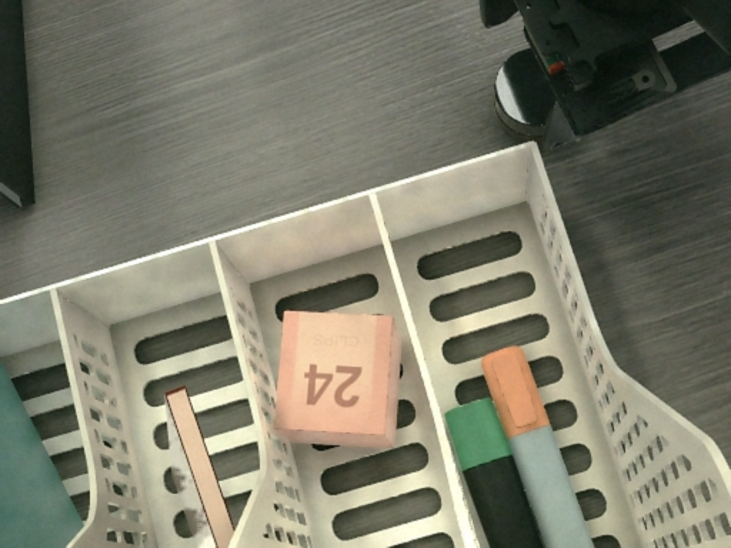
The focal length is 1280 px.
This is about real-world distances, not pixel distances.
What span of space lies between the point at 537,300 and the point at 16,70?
32.5cm

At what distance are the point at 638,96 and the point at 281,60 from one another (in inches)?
9.34

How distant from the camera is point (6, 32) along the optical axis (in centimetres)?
72.9

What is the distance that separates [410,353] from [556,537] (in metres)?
0.123

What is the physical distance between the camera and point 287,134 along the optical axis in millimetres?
728

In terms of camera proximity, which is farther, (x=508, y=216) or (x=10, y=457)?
(x=508, y=216)

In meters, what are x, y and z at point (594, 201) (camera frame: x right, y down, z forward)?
(0.125, -0.039, 0.700)

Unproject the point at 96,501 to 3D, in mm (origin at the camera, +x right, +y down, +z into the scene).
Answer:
(-123, 104, 585)

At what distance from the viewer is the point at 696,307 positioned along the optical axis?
2.231ft

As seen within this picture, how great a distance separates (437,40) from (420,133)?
0.057 meters

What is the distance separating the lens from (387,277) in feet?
2.284

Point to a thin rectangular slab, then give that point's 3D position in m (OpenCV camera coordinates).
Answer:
[197,481], at (-0.066, 0.081, 0.502)

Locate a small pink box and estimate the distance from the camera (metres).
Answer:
(356, 403), 0.622 metres

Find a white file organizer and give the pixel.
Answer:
(139, 304)

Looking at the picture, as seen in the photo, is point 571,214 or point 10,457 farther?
point 571,214

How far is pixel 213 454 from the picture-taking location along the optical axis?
688mm

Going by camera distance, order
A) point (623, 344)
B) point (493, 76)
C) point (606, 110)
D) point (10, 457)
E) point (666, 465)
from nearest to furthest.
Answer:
point (666, 465), point (606, 110), point (10, 457), point (623, 344), point (493, 76)

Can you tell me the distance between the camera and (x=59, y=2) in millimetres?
764

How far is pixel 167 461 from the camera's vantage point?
68.4 cm

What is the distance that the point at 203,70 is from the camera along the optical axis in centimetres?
74.3
